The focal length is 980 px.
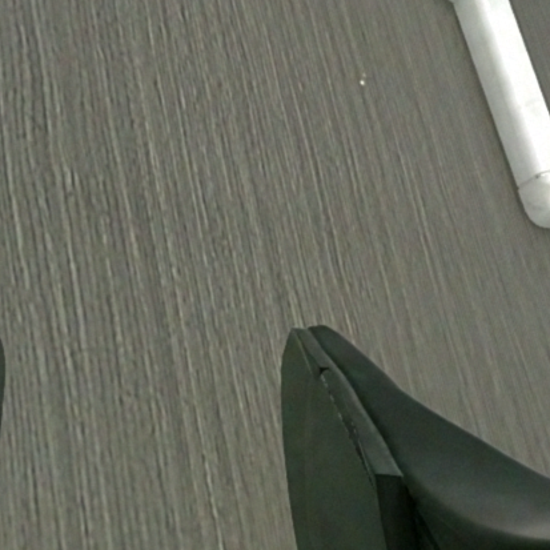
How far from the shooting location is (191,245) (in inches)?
16.69

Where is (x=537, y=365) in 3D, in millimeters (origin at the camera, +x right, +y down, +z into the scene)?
(141, 49, 532)

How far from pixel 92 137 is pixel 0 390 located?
0.279 metres

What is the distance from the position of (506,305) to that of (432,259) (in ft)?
0.179

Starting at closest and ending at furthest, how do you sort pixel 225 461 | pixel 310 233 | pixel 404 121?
pixel 225 461 < pixel 310 233 < pixel 404 121

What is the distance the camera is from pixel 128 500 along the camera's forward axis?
14.02 inches

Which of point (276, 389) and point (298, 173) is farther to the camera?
point (298, 173)

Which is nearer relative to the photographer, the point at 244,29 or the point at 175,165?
the point at 175,165

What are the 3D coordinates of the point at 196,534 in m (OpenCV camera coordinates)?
(-0.029, 0.097, 0.367)

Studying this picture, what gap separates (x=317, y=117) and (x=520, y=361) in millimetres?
167

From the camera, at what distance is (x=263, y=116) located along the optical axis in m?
0.486

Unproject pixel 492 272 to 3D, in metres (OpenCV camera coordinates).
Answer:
(0.119, -0.002, 0.543)

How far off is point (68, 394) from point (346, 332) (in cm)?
14.9

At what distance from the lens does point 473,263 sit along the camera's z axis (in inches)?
21.15

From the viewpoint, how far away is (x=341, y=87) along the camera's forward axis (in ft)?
1.751

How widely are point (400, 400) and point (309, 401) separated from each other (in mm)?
22

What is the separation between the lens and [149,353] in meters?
0.388

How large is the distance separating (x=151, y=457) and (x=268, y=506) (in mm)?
55

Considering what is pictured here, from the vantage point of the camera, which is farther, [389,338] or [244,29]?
[244,29]

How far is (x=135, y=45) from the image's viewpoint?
454mm

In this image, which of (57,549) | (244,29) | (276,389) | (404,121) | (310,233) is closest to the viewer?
(57,549)

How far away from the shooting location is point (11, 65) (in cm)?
40.7

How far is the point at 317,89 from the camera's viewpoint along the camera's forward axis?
0.521 m
